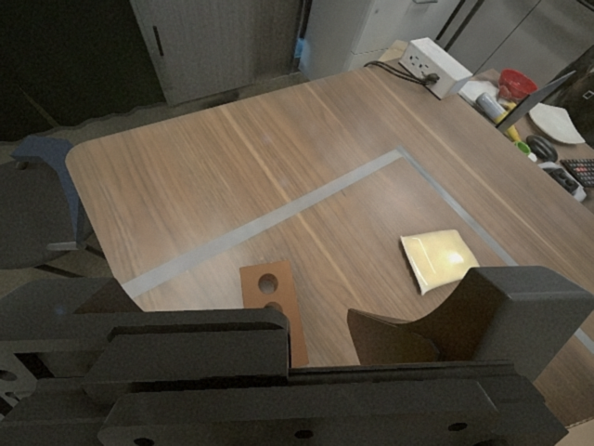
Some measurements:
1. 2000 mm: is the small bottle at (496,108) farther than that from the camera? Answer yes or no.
no
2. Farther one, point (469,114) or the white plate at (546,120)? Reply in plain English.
As for point (469,114) and the white plate at (546,120), the farther away is the white plate at (546,120).
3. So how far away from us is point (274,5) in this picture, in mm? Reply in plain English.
Point (274,5) appears at a camera distance of 1342 mm.
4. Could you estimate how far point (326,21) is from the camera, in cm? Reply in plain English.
In this image, the depth of point (326,21) is roughly 145.1 cm.
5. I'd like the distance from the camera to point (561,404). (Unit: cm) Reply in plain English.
Relative to the camera, point (561,404) sits at a depth of 27.7 cm.
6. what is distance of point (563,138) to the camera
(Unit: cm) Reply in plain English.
The z-distance from the camera to point (563,138) is 85.4 cm.
